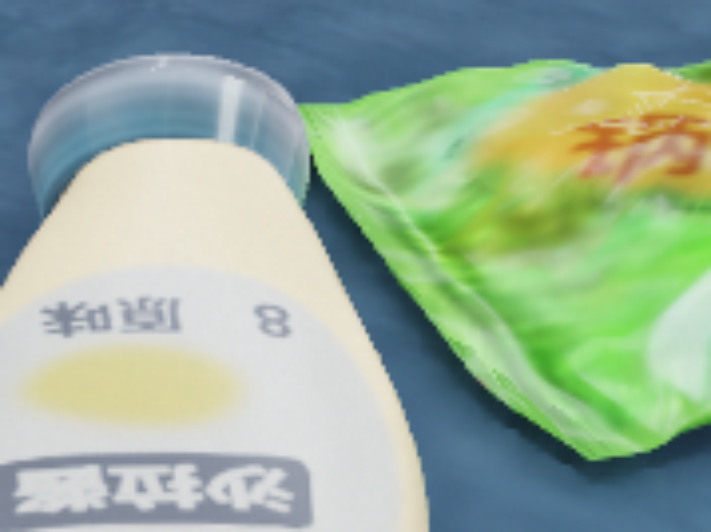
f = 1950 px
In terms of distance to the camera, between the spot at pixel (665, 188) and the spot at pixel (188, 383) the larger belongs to the spot at pixel (665, 188).
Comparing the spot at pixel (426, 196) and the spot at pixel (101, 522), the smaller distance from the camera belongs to the spot at pixel (101, 522).
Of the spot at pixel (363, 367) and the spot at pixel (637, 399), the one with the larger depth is the spot at pixel (637, 399).
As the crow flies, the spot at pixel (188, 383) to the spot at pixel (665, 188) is 12 cm.
